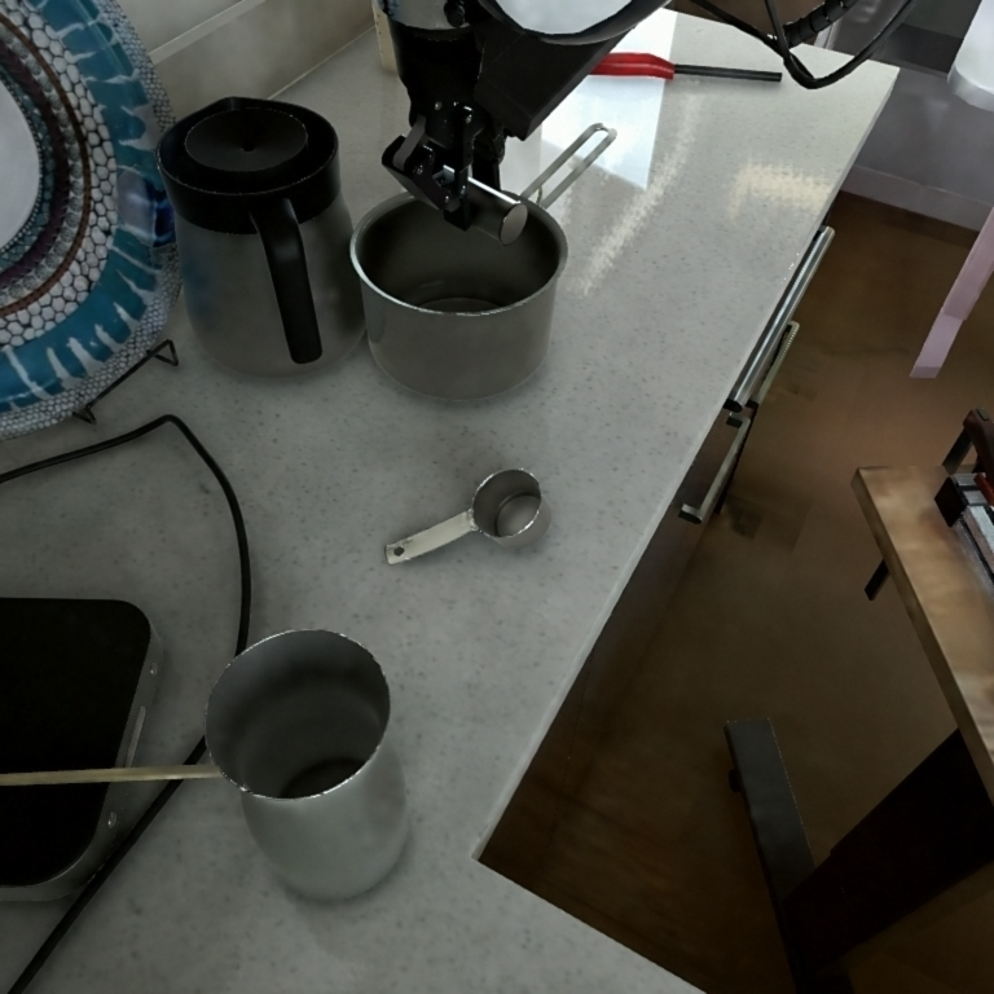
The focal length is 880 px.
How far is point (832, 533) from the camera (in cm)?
180.7
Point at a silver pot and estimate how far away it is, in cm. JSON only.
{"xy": [476, 343], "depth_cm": 67.3}
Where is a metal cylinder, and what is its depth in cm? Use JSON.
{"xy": [496, 207], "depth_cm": 64.1}
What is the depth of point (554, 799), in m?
1.069
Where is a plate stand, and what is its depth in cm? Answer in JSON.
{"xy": [109, 390], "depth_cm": 69.1}
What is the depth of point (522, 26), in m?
0.379
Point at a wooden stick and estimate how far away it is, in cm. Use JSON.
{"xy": [65, 778], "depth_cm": 48.5}
